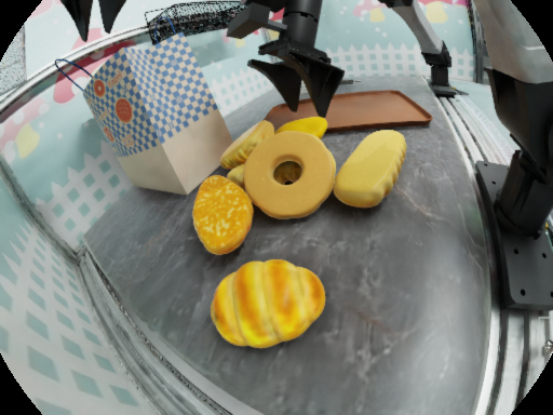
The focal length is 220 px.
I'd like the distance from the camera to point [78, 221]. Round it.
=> Maybe 40 cm.
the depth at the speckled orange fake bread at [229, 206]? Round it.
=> 22 cm from the camera.
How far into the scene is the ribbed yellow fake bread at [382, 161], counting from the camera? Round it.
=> The depth is 20 cm.
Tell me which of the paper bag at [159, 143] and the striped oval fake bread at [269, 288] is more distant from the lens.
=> My answer is the paper bag.
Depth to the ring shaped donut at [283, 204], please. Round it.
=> The camera is 23 cm from the ring shaped donut at [283, 204].
